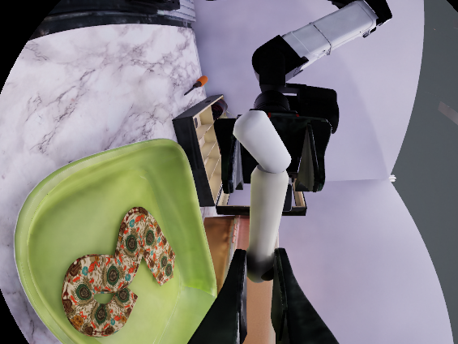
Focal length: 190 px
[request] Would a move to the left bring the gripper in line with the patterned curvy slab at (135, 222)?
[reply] Yes
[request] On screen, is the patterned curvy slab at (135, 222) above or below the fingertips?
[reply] Above
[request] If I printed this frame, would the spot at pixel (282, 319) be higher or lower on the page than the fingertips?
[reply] Lower
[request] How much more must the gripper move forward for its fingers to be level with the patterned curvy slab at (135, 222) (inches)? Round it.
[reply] 4
